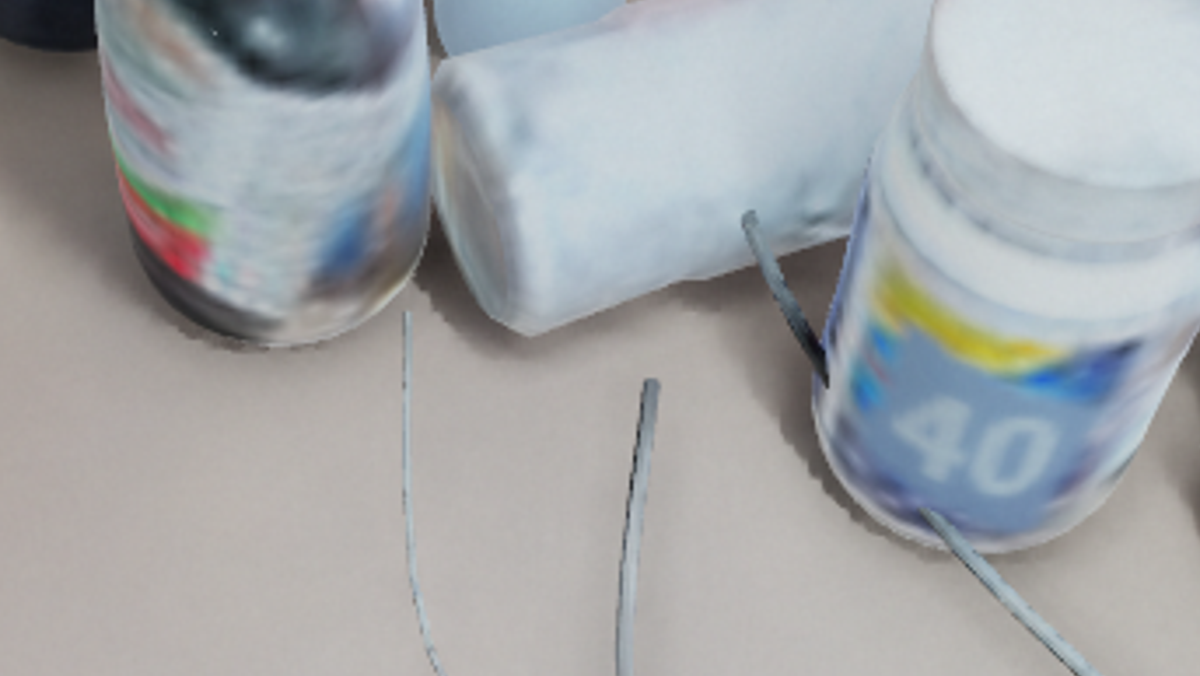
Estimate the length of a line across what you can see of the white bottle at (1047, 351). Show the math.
Real size ~ 5.7 cm
Edges: (840, 283), (1164, 390)
Size in the image = sqrt((1164 - 840)**2 + (390 - 283)**2) = 341 px
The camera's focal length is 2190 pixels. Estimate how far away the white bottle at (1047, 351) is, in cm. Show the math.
Depth = focal length * real size / size in the image = 2190 * 5.7 / 341 = 36.6 cm
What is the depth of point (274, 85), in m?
0.369
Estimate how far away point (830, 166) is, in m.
0.409
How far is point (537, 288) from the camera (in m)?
0.404
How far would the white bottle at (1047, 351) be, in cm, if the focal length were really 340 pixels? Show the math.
Depth = focal length * real size / size in the image = 340 * 5.7 / 341 = 5.7 cm
